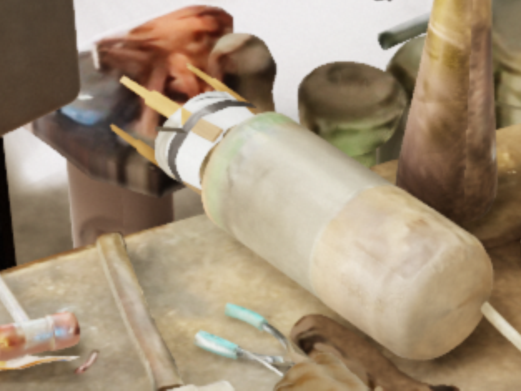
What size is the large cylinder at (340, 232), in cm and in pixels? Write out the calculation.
Actual size: about 32.9 cm
Endpoints: (211, 146), (477, 323)
Size in the image = sqrt((477 - 211)^2 + (323 - 146)^2) = 320 px
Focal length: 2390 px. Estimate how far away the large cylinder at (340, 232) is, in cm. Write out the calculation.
Depth = focal length * actual size / size in the image = 2390 * 32.9 / 320 = 245.7 cm
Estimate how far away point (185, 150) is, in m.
2.439
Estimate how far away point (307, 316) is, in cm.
233.4
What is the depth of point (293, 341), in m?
2.311
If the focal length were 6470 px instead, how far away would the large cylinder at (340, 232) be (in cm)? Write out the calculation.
Depth = focal length * actual size / size in the image = 6470 * 32.9 / 320 = 665.2 cm
